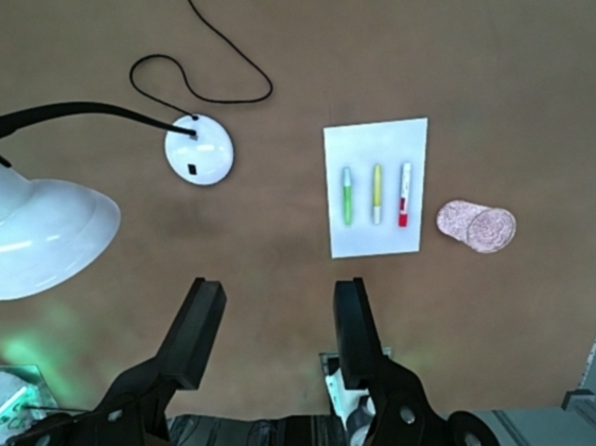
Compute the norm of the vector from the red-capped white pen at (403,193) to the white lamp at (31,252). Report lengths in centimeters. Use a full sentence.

Taking depth into account, the red-capped white pen at (403,193) and the white lamp at (31,252) are 51.8 cm apart.

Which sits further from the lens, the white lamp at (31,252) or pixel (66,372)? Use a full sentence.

As for pixel (66,372) and the white lamp at (31,252), the farther away is pixel (66,372).

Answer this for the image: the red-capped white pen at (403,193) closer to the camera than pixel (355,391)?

yes

